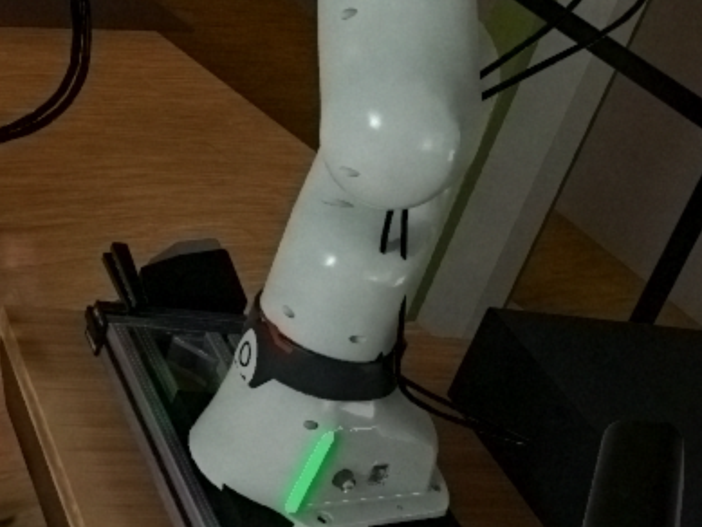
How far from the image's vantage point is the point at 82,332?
1360 mm

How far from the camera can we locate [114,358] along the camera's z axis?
4.301 feet

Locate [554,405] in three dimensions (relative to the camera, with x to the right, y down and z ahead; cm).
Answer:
(18.9, 13.3, 136.0)

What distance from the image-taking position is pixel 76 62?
107.0cm

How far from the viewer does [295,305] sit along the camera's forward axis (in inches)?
42.02

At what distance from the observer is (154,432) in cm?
119.9

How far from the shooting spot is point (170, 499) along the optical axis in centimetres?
115.8

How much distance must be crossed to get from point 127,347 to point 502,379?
38.1cm

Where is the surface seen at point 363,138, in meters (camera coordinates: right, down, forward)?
(0.007, -0.080, 0.924)

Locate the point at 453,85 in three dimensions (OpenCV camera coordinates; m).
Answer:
(0.066, -0.115, 0.938)

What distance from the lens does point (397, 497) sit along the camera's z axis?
3.878 feet

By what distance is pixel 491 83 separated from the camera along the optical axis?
1.03m

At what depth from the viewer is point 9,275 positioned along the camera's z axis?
2.84 m
